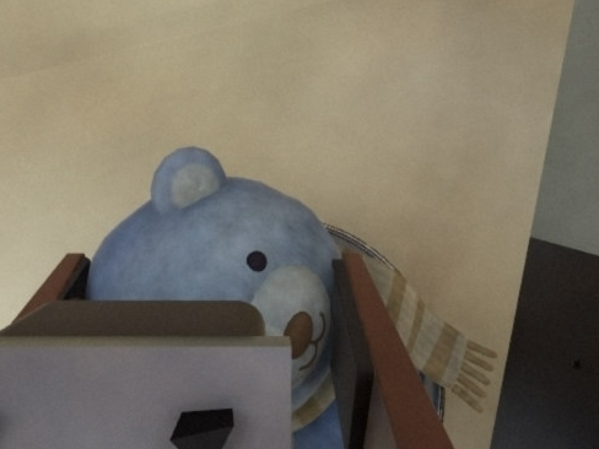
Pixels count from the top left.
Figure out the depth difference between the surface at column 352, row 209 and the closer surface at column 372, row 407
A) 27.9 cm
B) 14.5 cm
B

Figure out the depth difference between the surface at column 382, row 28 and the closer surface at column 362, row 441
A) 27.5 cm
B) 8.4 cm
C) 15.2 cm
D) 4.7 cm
C

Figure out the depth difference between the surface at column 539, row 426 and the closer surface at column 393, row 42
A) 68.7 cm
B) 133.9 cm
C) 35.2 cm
C

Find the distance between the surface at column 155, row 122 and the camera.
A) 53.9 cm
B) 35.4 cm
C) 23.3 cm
C

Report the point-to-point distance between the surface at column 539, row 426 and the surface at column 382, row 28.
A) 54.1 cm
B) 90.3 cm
A

